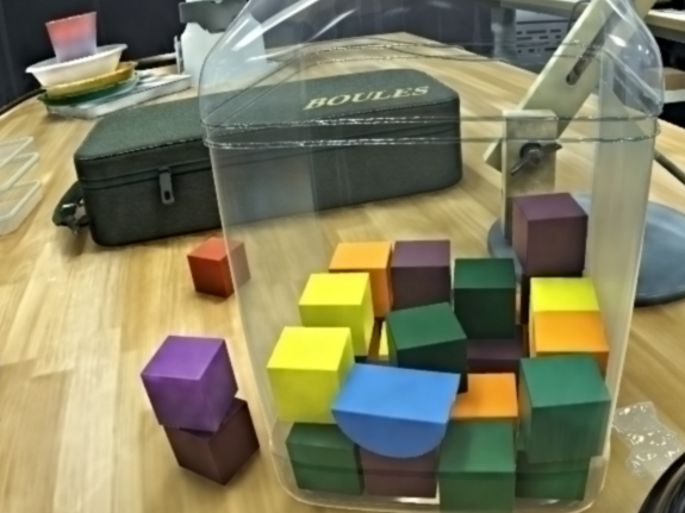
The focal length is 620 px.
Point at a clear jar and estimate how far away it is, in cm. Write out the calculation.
Location: (464, 201)
Edge pixels: (218, 204), (648, 204)
Span in the image = 648 − 218 = 430 px
Actual span ≈ 11.0 cm
Distance = focal length × actual span ÷ span in the image = 620 × 11.0 ÷ 430 = 15.9 cm
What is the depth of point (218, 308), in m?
0.341
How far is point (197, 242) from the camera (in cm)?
42.1
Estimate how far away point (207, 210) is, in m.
0.426
